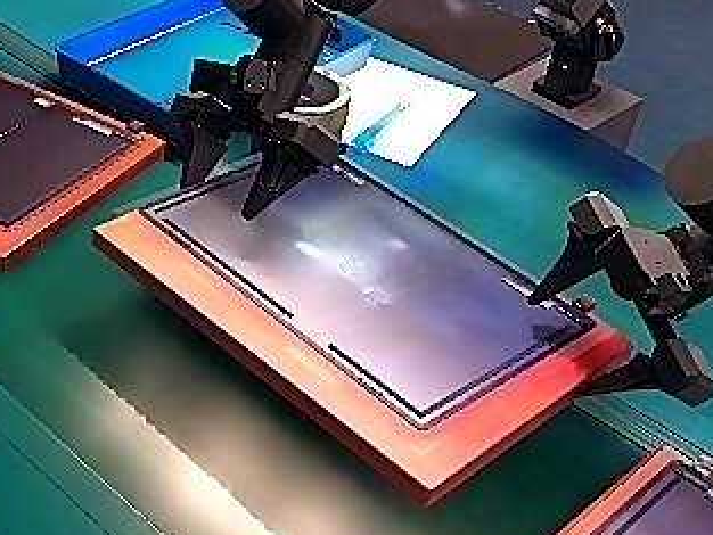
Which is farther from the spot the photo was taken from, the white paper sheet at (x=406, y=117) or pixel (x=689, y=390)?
Of the two, the white paper sheet at (x=406, y=117) and pixel (x=689, y=390), the farther is the white paper sheet at (x=406, y=117).
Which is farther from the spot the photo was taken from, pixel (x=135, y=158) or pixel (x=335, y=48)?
Of the two, pixel (x=135, y=158) and pixel (x=335, y=48), the farther is pixel (x=335, y=48).
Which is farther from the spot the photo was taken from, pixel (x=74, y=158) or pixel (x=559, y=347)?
Of the two, pixel (x=74, y=158) and pixel (x=559, y=347), the farther is pixel (x=74, y=158).
